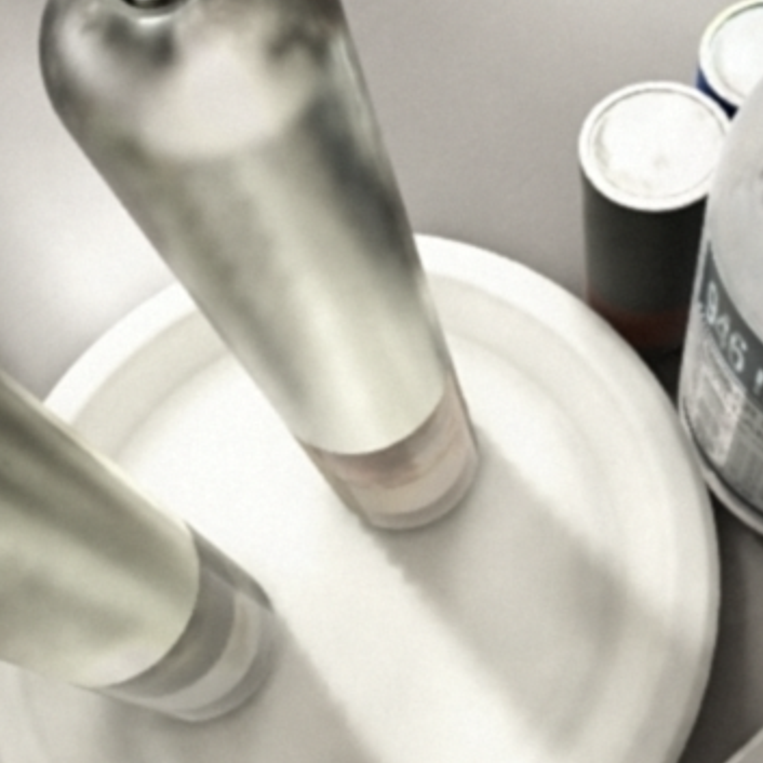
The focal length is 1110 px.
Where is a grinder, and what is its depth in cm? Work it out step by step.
Location: (236, 658)
Edges: (152, 710), (239, 565)
Span in the image = √((239 − 152)² + (710 − 565)²) = 169 px
Real span ≈ 4.6 cm
Distance from the camera = focal length × real span ÷ span in the image = 1110 × 4.6 ÷ 169 = 30.2 cm
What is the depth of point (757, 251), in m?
0.229
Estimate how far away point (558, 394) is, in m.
0.358
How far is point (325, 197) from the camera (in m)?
0.190
